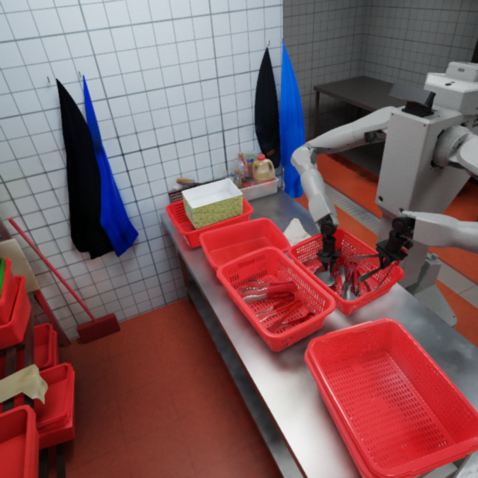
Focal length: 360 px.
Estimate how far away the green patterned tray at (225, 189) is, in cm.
205.4
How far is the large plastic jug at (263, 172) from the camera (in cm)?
238.9
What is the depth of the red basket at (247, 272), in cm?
159.9
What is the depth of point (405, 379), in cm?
117.5
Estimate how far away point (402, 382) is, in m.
1.17
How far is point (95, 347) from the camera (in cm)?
247.2
